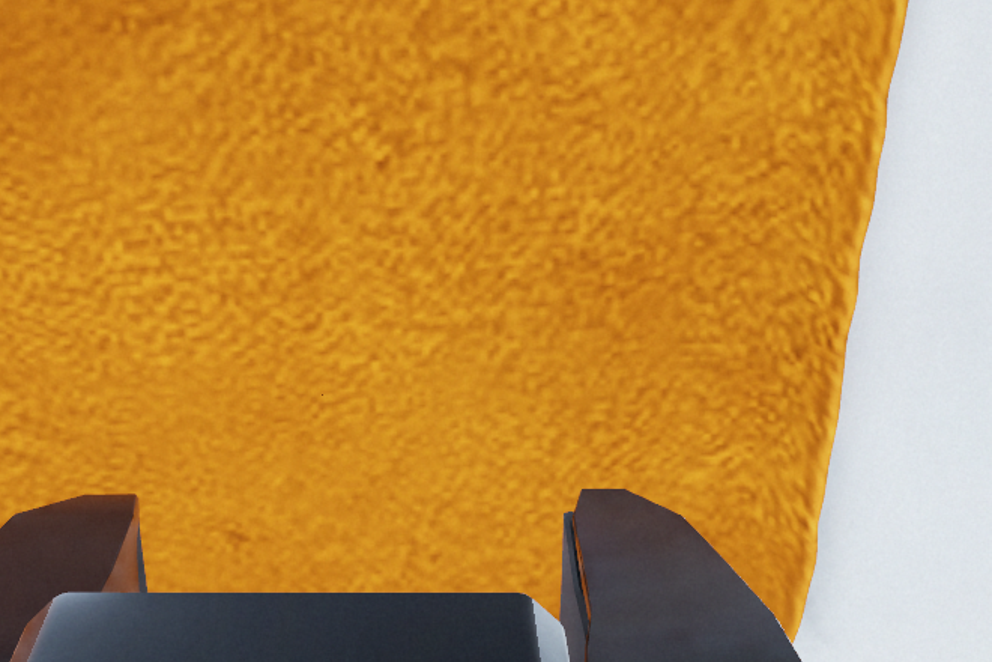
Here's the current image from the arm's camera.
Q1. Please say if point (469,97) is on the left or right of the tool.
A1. Right

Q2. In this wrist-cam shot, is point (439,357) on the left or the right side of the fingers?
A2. Right

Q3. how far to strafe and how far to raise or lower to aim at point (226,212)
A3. 1.9cm to the left; 1.9cm up

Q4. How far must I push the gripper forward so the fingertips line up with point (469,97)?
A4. Roughly 6.0cm

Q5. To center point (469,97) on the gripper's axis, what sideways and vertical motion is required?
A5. 1.4cm to the right; 3.4cm up

